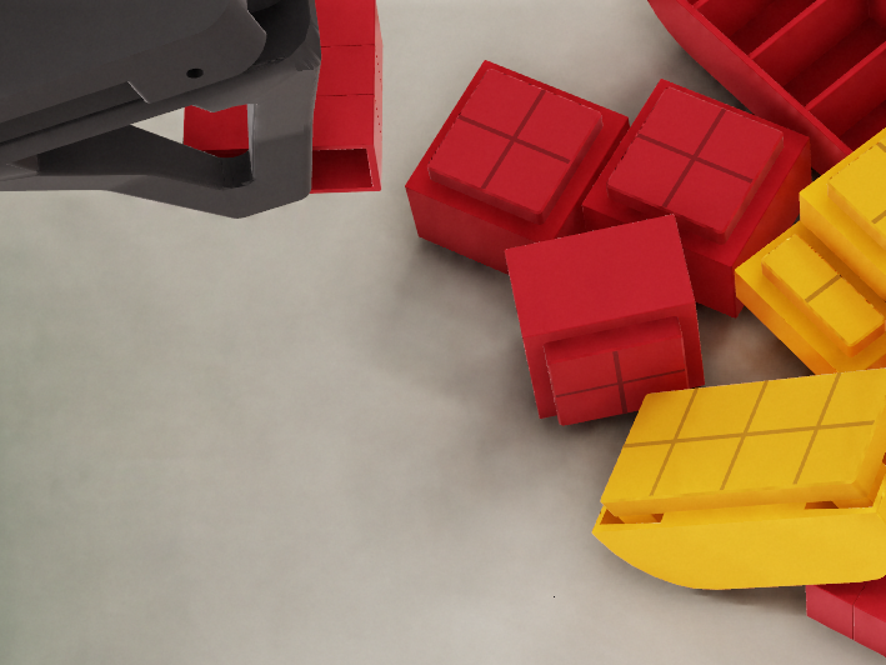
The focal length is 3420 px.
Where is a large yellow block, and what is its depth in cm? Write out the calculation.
Location: (735, 500)
Edges: (735, 383), (746, 587)
Apparent size = √((746 − 735)² + (587 − 383)²) = 204 px
True size ≈ 3.6 cm
Depth = focal length × true size / apparent size = 3420 × 3.6 / 204 = 60.4 cm
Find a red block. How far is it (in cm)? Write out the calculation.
Location: (617, 353)
Edges: (590, 231), (628, 412)
Apparent size = √((628 − 590)² + (412 − 231)²) = 185 px
True size ≈ 3.6 cm
Depth = focal length × true size / apparent size = 3420 × 3.6 / 185 = 66.6 cm
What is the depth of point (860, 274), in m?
0.63
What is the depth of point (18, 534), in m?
0.65
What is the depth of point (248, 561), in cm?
64.3
